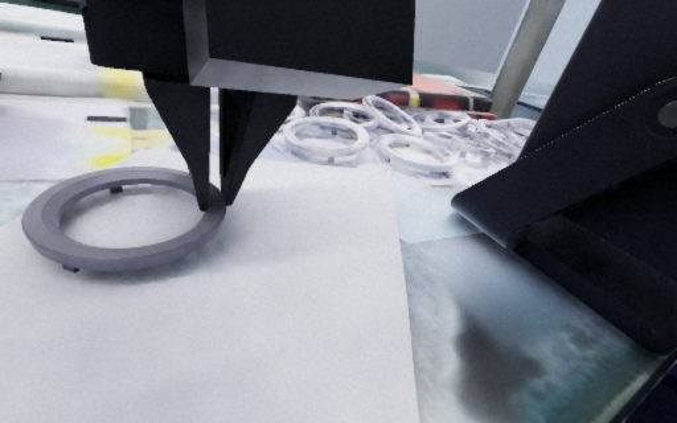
Prompt: Taking the spot at (173, 398) as the closer one, how much farther is the spot at (366, 358)?
A: 2.6 cm
B: 0.3 cm
C: 1.2 cm
D: 0.6 cm
Response: A

Prompt: How far does the camera sit from the grey ring at (58, 245)?
A: 12.8 cm
B: 109.7 cm
C: 26.2 cm
D: 53.6 cm
Response: A

Prompt: Need to know the nearer one: the spot at (410, 370) or the spot at (394, 212).
A: the spot at (394, 212)
B: the spot at (410, 370)
Response: B

Prompt: Now determine: the spot at (598, 274) or the spot at (250, 251), which is farther from the camera?
A: the spot at (598, 274)
B: the spot at (250, 251)
Response: A

Prompt: Looking at this photo, what's the depth of the spot at (415, 411)?
A: 11.5 cm
B: 23.8 cm
Response: A

Prompt: What is the true 3D distance from the grey ring at (58, 245) to the spot at (250, 251)?
A: 7.8 cm
B: 1.8 cm
C: 3.8 cm
D: 0.9 cm
Response: A

Prompt: Using depth, how far is the spot at (366, 358) from the spot at (598, 274)?
A: 10.4 cm
B: 16.4 cm
Response: B

Prompt: The spot at (410, 370) is how far from the spot at (394, 212)?
A: 7.6 cm
B: 12.7 cm
Response: B

